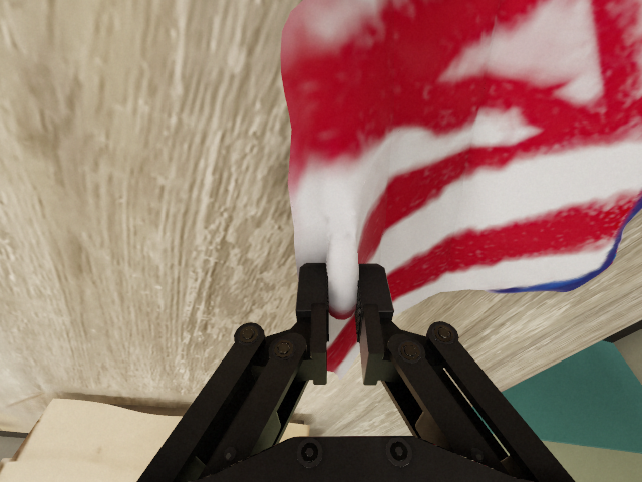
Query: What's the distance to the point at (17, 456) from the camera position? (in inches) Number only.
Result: 13.3
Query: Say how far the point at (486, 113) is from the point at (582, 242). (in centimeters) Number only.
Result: 12.1
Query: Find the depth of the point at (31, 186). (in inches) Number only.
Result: 7.3
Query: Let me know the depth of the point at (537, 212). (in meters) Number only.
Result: 0.188
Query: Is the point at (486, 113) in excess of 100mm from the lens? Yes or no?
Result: Yes
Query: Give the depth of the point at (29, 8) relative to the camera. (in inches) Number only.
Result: 5.0
